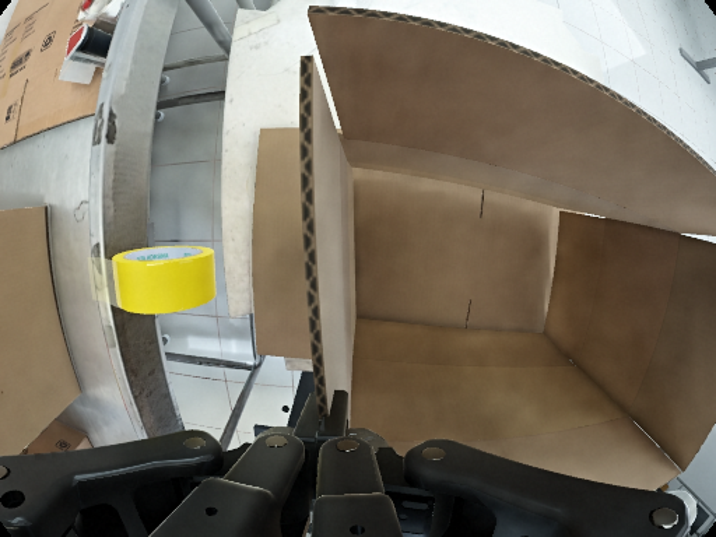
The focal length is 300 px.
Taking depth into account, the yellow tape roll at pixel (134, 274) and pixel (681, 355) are 51.3 cm apart.
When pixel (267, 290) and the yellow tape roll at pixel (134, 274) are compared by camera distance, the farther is pixel (267, 290).
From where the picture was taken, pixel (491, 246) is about 43.4 cm away.
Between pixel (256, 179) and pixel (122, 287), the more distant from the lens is pixel (256, 179).
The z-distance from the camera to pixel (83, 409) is 36.5 cm.
